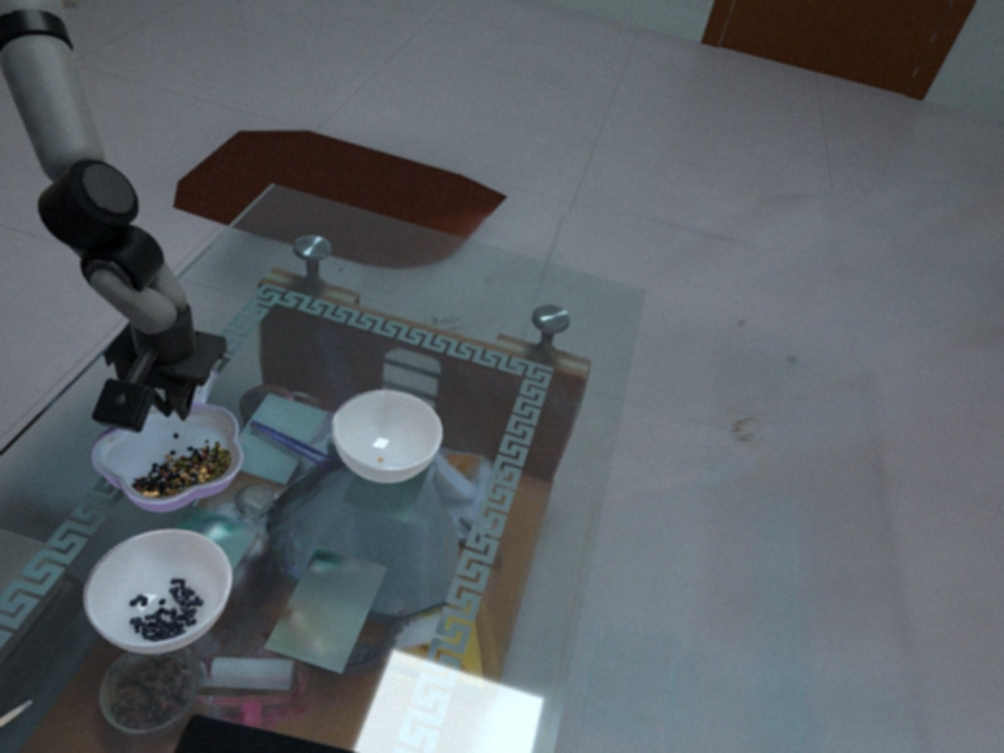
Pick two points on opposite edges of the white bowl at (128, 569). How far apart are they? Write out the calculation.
Physical span ≈ 12.1 cm
Edge pixels: (108, 640), (210, 538)
Span in the image = √((210 − 108)² + (640 − 538)²) = 144 px
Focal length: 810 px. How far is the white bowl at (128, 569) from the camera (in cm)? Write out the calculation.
Depth = focal length × physical span ÷ span in the image = 810 × 12.1 ÷ 144 = 68.1 cm
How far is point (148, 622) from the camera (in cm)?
73.2
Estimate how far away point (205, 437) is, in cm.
91.1
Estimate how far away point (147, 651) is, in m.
0.682
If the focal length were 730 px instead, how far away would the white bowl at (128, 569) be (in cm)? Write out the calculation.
Depth = focal length × physical span ÷ span in the image = 730 × 12.1 ÷ 144 = 61.3 cm
